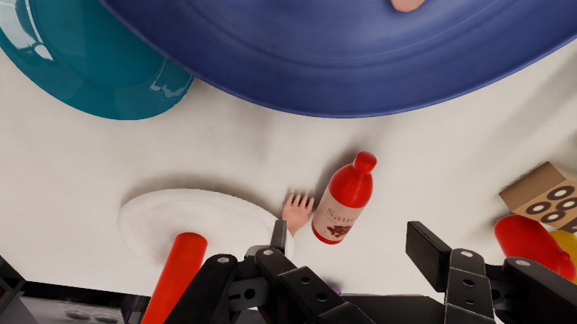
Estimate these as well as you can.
Input: The small toy food box at (545, 196) — depth?
Output: Seen from the camera, the small toy food box at (545, 196) lies at a depth of 8 inches.
Input: Tell me: the spot at (398, 235) or the spot at (112, 258), which is nearer the camera?
Output: Of the spot at (398, 235) and the spot at (112, 258), the camera is closer to the spot at (398, 235).
Input: Are the camera and the pink fork at (296, 211) separated by more than 6 inches? Yes or no?
Output: Yes.
Input: Distance between the small toy food box at (545, 196) and the spot at (58, 73) please
Output: distance from the small toy food box at (545, 196) to the spot at (58, 73) is roughly 13 inches
Input: How far off is the spot at (530, 172) from whoever took this picture?
Output: The estimated depth of the spot at (530, 172) from the camera is 8 inches.
Input: How much distance separates the camera from the spot at (371, 42)?
Output: The distance between the lens and the spot at (371, 42) is 6 inches.
Input: Length of the straight line joining the spot at (96, 295) and the pink fork at (296, 211)?
Output: Measured point to point, the spot at (96, 295) and the pink fork at (296, 211) are 57 inches apart.
Input: Which of the spot at (10, 3) and the spot at (58, 73) is at the greater distance from the camera?
Output: Ranking the spot at (10, 3) and the spot at (58, 73) by depth, the farther comes out as the spot at (58, 73).
